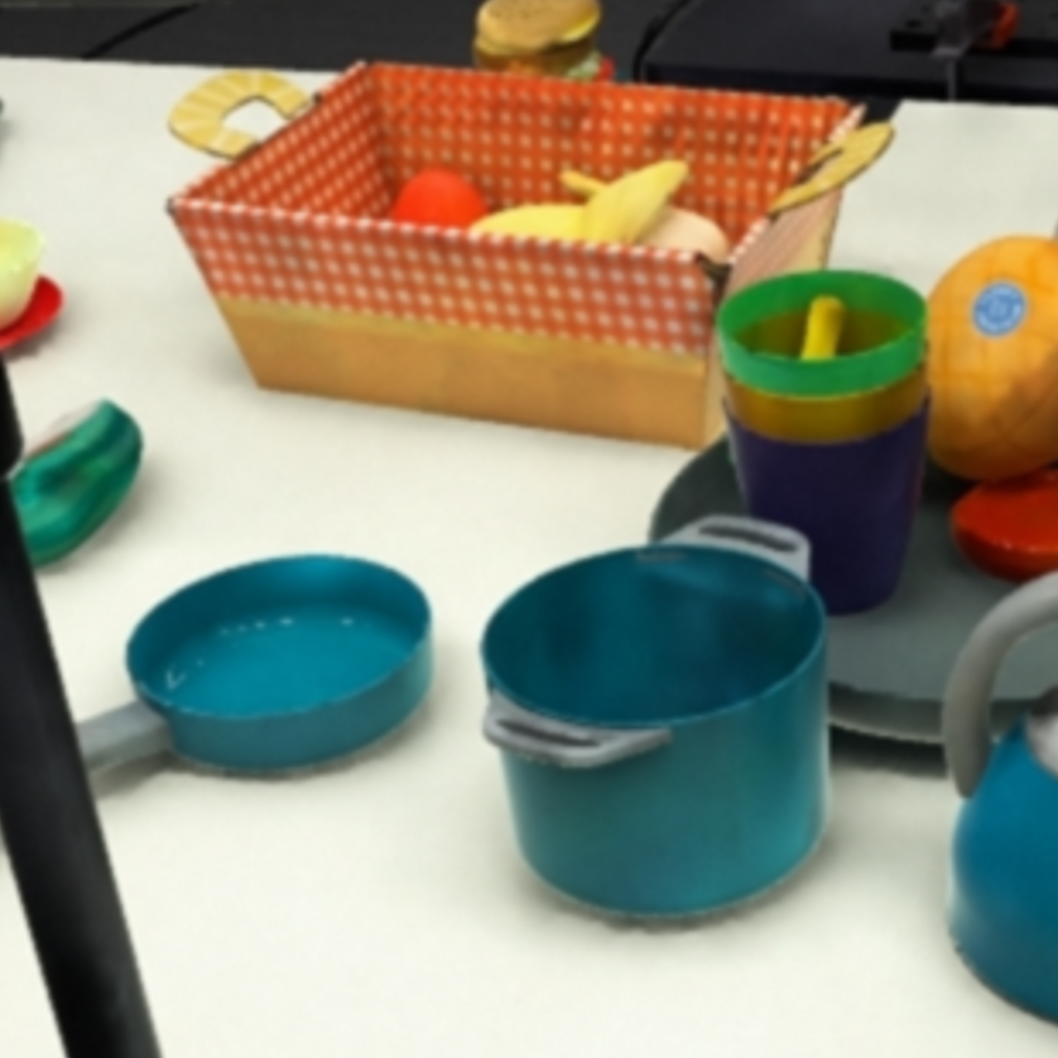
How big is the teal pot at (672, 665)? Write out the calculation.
Actual span ≈ 11.4 cm
Edge pixels: (483, 726), (827, 711)
Span in pixels = √((827 − 483)² + (726 − 711)²) = 344 px
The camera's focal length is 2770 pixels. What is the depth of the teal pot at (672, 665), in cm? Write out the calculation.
Depth = focal length × actual span / span in pixels = 2770 × 11.4 / 344 = 91.8 cm
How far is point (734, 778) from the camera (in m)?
0.875
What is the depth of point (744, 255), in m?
1.126
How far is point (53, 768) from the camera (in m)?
0.645
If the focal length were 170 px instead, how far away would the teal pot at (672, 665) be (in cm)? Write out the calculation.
Depth = focal length × actual span / span in pixels = 170 × 11.4 / 344 = 5.6 cm
